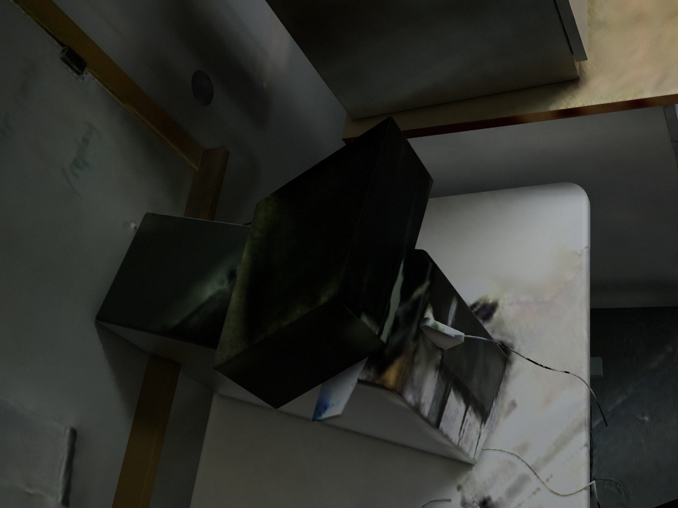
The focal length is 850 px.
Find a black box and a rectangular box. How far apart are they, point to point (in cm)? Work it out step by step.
Black box: pixel (310, 236), depth ≈ 114.0 cm
Rectangular box: pixel (447, 410), depth ≈ 133.5 cm
Offset in the image plane ≈ 33.9 cm
Depth offset = 133.5 - 114.0 = 19.5 cm
Straight-line distance = √(offset in the image plane² + depth offset²) = √(33.9² + 19.5²) = 39.1 cm
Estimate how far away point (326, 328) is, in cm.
112.2
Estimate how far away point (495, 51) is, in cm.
149.8
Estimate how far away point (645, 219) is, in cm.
183.2
